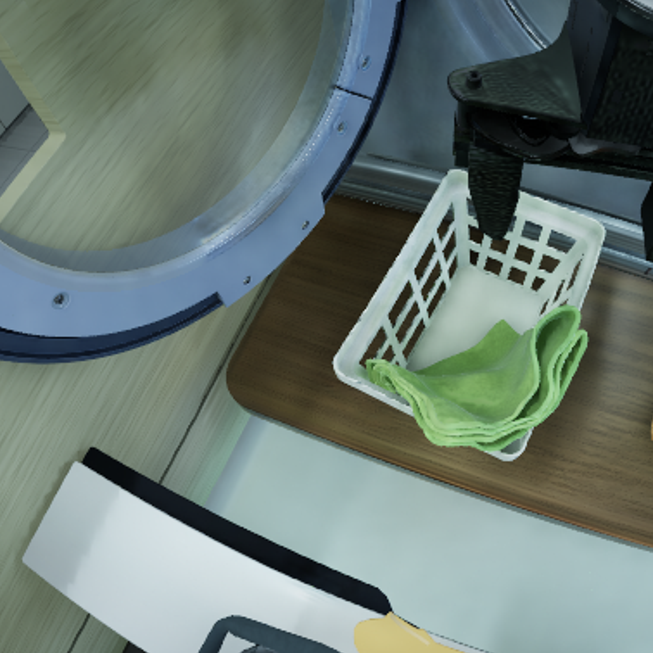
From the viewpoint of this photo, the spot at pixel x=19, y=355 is 16.8 centimeters away.
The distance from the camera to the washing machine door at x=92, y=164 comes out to 14.9 centimeters.
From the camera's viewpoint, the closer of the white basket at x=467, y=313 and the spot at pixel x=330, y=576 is the spot at pixel x=330, y=576.
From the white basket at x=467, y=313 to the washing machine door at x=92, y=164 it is 24.4 centimeters.
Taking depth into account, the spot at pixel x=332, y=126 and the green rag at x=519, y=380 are 14.3 centimeters apart.
